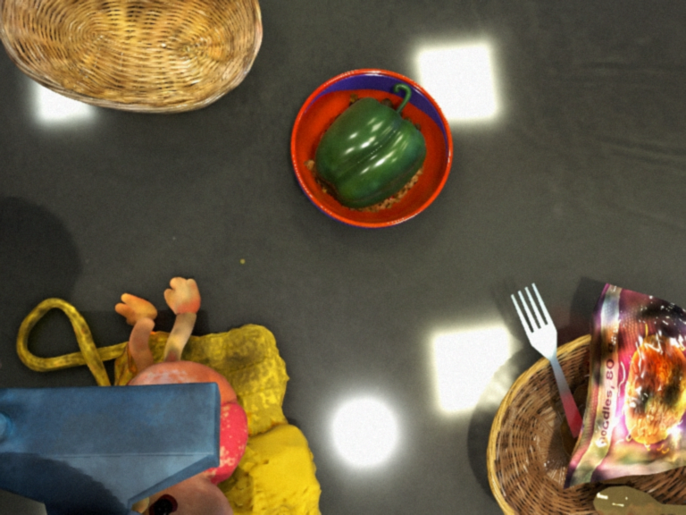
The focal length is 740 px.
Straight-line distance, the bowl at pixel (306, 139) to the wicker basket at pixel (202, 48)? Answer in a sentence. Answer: The wicker basket at pixel (202, 48) lies at a distance from the bowl at pixel (306, 139) of about 13.0 centimetres.
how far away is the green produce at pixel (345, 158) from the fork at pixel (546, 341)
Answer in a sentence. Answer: The 3D distance between the fork at pixel (546, 341) and the green produce at pixel (345, 158) comes to 22.0 centimetres.
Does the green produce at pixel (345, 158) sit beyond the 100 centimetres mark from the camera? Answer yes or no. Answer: no
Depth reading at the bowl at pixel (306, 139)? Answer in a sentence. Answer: From where the picture was taken, the bowl at pixel (306, 139) is about 66.3 centimetres away.
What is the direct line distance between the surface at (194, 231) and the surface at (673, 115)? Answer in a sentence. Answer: The distance separating the surface at (194, 231) and the surface at (673, 115) is roughly 46.1 centimetres.
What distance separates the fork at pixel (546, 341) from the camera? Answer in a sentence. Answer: In this image, the depth of the fork at pixel (546, 341) is roughly 60.5 centimetres.
